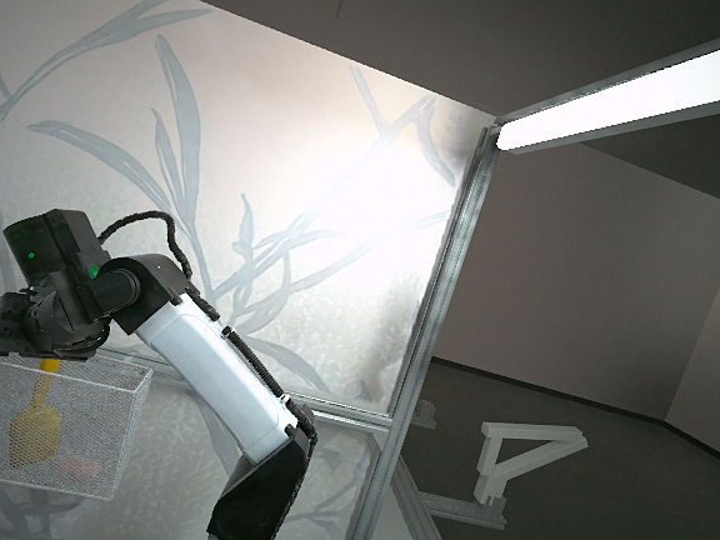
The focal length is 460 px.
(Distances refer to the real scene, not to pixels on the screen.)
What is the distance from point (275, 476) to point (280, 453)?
2.4 centimetres

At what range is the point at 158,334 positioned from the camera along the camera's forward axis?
434mm

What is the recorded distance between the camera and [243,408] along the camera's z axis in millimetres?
448

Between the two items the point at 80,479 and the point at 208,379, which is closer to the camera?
the point at 208,379

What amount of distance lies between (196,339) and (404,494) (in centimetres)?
108.7

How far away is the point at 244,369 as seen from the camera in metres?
0.457

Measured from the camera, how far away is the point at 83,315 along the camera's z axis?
0.439m

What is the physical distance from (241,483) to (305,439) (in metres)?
0.071

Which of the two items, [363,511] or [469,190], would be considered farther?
[363,511]

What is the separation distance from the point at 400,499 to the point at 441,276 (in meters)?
0.823

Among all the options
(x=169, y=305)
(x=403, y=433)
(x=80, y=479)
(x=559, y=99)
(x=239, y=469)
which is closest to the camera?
(x=169, y=305)

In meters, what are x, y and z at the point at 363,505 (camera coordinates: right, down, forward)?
(0.006, 0.434, 0.840)

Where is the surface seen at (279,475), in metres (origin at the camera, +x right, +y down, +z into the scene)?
(-0.077, 0.196, 0.431)

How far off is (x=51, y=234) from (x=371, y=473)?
65.2cm

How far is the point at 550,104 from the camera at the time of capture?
0.606m

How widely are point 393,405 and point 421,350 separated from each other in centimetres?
11.9

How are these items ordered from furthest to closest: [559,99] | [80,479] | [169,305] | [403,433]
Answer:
[403,433] > [80,479] > [559,99] > [169,305]

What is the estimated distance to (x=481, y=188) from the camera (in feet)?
2.541

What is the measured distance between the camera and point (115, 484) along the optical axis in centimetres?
64.8

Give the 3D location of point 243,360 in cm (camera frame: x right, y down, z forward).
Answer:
(-12.0, 9.3, 46.4)

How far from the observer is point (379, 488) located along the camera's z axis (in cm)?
82.8

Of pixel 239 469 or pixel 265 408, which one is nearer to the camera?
pixel 265 408

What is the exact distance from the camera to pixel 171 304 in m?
0.432
